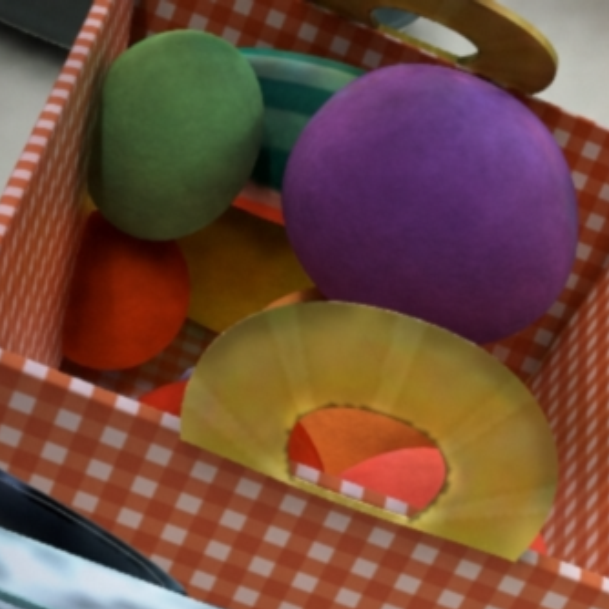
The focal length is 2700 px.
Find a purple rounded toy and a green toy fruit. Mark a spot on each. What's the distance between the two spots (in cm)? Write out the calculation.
Purple rounded toy: pixel (440, 237), depth: about 68.4 cm
Green toy fruit: pixel (163, 188), depth: about 70.6 cm
Gap across the image: about 7.5 cm
Depth gap = 70.6 - 68.4 = 2.2 cm
Straight-line distance = sqrt(gap across the image^2 + depth gap^2) = sqrt(7.5^2 + 2.2^2) = 7.8 cm
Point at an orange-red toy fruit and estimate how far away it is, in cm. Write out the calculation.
Location: (152, 279)
Edges: (71, 283), (187, 312)
Apparent span = sqrt((187 - 71)^2 + (312 - 283)^2) = 120 px
Actual span: about 3.4 cm
Depth = focal length * actual span / apparent span = 2700 * 3.4 / 120 = 76.5 cm
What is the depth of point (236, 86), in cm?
71.0
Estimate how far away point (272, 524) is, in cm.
57.3
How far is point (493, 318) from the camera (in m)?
0.701
